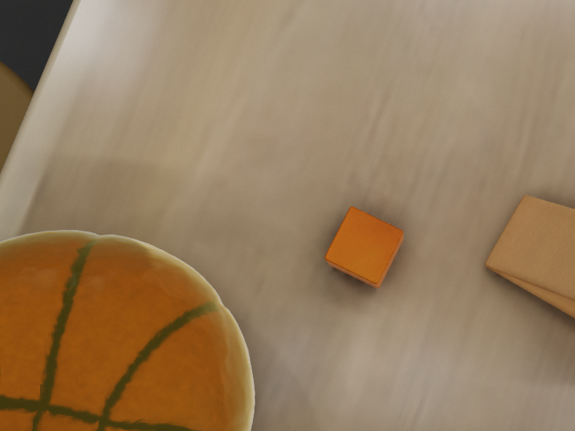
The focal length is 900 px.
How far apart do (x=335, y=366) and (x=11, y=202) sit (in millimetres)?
167

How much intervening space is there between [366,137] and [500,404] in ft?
0.437

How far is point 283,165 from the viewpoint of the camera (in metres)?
0.411

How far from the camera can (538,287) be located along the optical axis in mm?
365

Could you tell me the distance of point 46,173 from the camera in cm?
42.3

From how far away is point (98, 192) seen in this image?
0.418m

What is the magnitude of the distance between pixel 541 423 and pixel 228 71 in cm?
21.2

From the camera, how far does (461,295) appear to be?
1.284ft

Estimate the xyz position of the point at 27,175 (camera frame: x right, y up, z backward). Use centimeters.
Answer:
(-11.9, 1.8, -42.3)

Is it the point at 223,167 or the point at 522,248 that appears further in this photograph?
the point at 223,167

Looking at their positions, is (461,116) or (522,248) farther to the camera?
(461,116)

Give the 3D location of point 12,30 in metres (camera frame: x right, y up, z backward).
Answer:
(-0.456, 0.307, -1.533)

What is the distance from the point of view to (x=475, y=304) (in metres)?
0.390

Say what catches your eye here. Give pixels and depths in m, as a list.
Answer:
- light orange block [574,275]: 0.353 m
- small orange cube [369,251]: 0.375 m

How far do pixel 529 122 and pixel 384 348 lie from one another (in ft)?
0.399

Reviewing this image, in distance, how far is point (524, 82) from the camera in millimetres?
404

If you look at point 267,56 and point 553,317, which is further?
point 267,56

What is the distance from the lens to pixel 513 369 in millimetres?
384
